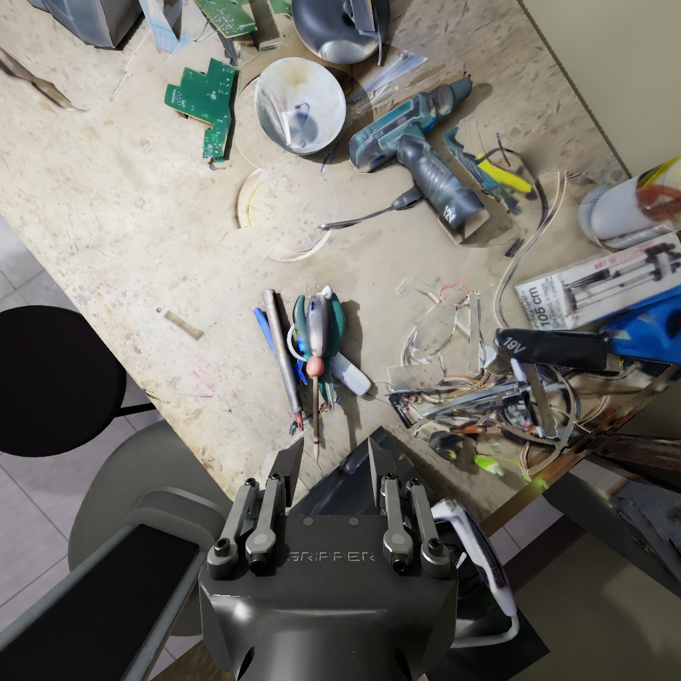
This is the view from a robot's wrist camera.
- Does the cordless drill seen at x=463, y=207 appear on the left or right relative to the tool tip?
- Right
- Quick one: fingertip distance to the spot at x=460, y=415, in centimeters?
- Roughly 26.4 centimeters
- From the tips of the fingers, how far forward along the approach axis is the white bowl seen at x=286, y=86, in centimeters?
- Roughly 18.5 centimeters
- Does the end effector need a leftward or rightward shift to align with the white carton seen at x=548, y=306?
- Right
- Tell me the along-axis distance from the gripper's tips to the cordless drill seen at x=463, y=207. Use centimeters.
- Roughly 16.4 centimeters
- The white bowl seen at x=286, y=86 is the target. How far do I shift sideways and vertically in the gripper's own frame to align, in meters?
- Left 0.068 meters and up 0.397 meters
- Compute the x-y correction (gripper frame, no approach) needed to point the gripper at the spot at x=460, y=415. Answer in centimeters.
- Right 18.6 centimeters and down 5.6 centimeters
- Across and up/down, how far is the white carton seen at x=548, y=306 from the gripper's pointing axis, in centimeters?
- Right 28.9 centimeters and up 10.8 centimeters
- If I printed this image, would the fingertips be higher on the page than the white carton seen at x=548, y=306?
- No
